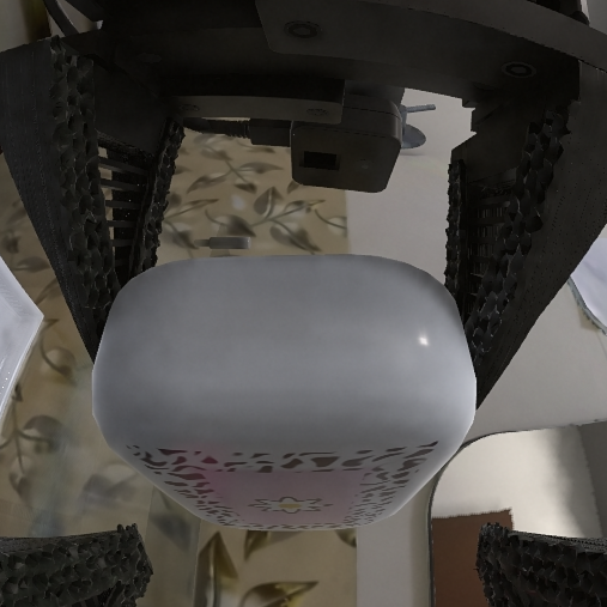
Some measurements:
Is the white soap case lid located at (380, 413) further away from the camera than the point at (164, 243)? no
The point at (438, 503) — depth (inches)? It's about 10.0 inches away.
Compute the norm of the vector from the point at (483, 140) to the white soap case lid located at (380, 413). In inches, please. approx 2.8 inches
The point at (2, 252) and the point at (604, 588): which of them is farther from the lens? Farther: the point at (2, 252)
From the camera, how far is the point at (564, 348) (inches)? Roughly 13.5 inches from the viewpoint.
